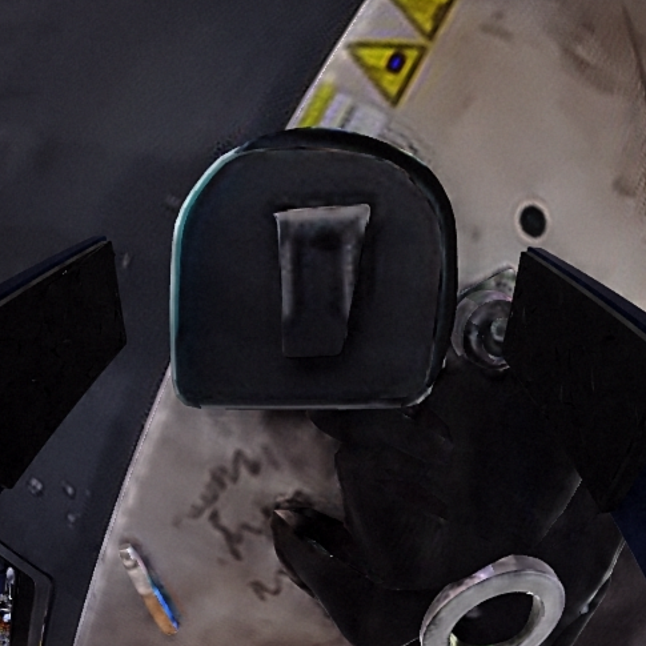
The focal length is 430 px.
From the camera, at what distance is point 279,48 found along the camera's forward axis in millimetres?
155

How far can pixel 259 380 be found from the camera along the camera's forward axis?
10.1 cm

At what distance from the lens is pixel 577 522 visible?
132mm

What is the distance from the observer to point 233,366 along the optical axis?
10.1 centimetres

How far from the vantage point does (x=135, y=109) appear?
15.6 cm

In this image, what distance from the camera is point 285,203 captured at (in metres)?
0.098

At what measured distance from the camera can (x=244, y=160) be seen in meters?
0.097

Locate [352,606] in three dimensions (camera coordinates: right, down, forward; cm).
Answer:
(1.1, 9.9, 12.6)

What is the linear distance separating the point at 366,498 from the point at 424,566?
1.18 inches

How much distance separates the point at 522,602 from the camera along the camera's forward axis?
0.408 feet

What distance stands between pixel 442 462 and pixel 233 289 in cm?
8.6

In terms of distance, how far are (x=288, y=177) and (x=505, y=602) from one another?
6.36 inches

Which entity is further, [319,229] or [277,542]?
[277,542]

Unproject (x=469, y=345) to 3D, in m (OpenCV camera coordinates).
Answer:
(0.047, 0.007, 0.131)

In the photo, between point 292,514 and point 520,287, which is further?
point 292,514

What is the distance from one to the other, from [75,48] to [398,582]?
0.861 ft

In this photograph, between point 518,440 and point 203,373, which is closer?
point 203,373
